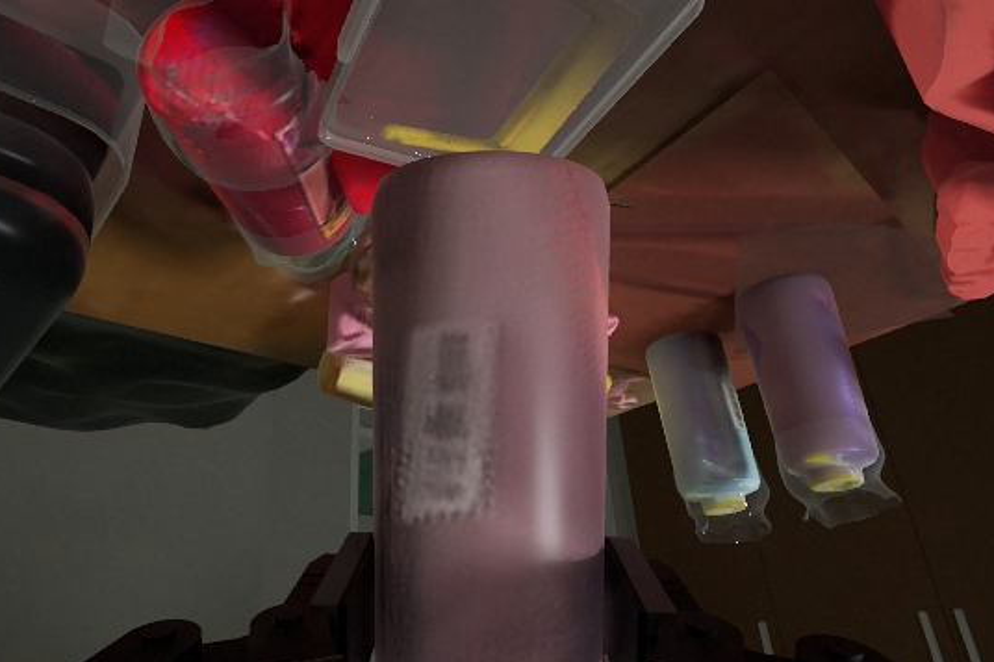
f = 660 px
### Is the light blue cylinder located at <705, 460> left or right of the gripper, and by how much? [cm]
Maybe 13.9 cm right.

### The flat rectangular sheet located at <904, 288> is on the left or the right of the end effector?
The flat rectangular sheet located at <904, 288>? right.

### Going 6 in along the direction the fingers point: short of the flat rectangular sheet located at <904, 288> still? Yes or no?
Yes.

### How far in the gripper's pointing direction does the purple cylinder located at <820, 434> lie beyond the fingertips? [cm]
Roughly 21.1 cm ahead of the tips.

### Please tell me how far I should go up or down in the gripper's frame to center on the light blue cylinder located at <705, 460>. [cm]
Move 4.4 cm down.

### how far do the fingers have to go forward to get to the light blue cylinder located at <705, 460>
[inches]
10.9 in.

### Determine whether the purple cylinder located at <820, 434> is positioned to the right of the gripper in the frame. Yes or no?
Yes.

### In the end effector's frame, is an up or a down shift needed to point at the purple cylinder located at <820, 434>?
Move the gripper down.

